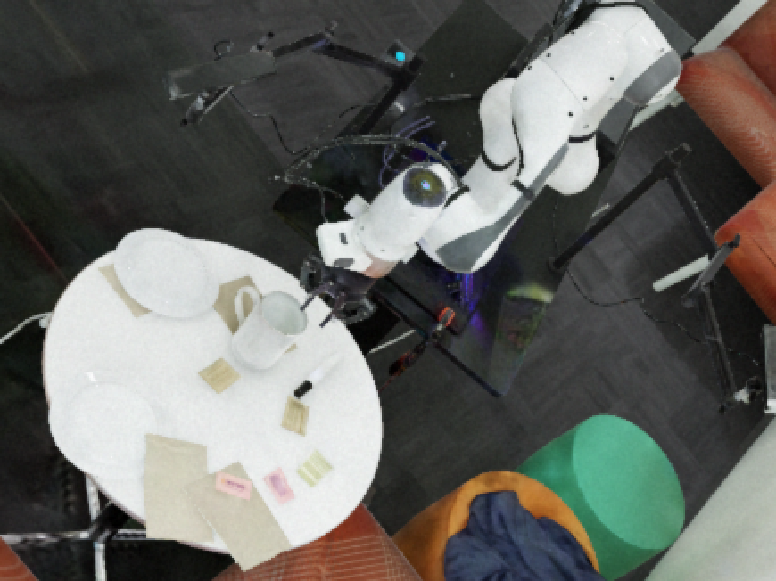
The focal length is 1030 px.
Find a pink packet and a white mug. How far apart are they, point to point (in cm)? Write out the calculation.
Pink packet: pixel (231, 485), depth ≈ 164.3 cm
White mug: pixel (272, 339), depth ≈ 172.0 cm
Difference in the image plane ≈ 23.9 cm
Depth difference = 172.0 − 164.3 = 7.7 cm
Total distance = √(difference in the image plane² + depth difference²) = √(23.9² + 7.7²) = 25.1 cm
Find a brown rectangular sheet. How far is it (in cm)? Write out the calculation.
Location: (259, 535)
Opposite edges: (210, 474), (265, 561)
Span in the image = √((265 − 210)² + (561 − 474)²) = 103 px
Actual span ≈ 16.3 cm
Depth = focal length × actual span / span in the image = 1030 × 16.3 / 103 = 163.0 cm
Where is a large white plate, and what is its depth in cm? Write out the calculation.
Location: (93, 403)
Opposite edges: (60, 387), (146, 452)
Span in the image = √((146 − 60)² + (452 − 387)²) = 108 px
Actual span ≈ 16.1 cm
Depth = focal length × actual span / span in the image = 1030 × 16.1 / 108 = 153.5 cm
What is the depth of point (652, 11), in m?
2.69
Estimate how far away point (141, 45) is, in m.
3.10
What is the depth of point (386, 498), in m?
2.74
